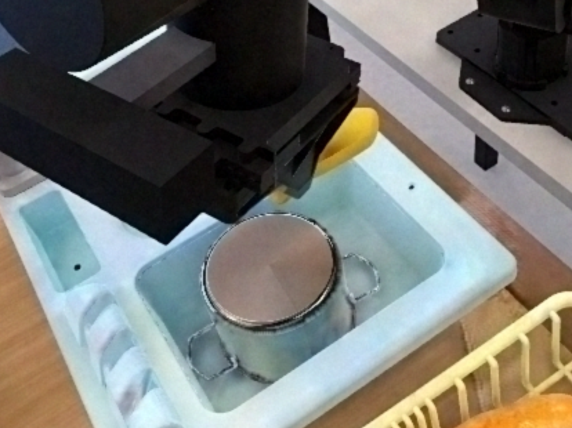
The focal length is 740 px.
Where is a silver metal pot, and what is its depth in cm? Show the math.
Pixel: (246, 285)
Edges: (212, 380), (326, 228)
Size in the image = √((326 - 212)² + (380 - 228)²) = 190 px
True size ≈ 12.2 cm
Depth = focal length × true size / size in the image = 740 × 12.2 / 190 = 47.5 cm
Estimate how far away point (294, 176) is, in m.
0.374
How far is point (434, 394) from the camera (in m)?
0.424
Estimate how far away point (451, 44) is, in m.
0.743
